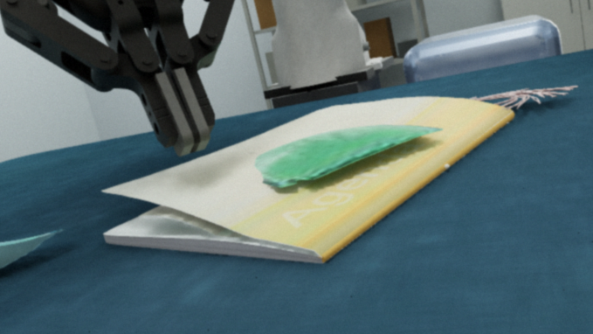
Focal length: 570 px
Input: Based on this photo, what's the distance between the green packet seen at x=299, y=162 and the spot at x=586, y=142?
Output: 0.140 m
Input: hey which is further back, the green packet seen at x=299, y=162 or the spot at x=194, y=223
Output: the green packet seen at x=299, y=162
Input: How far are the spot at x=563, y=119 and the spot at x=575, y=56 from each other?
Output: 0.280 m
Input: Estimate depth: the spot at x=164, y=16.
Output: 0.280 m
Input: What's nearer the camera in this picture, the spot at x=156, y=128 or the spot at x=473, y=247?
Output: the spot at x=473, y=247
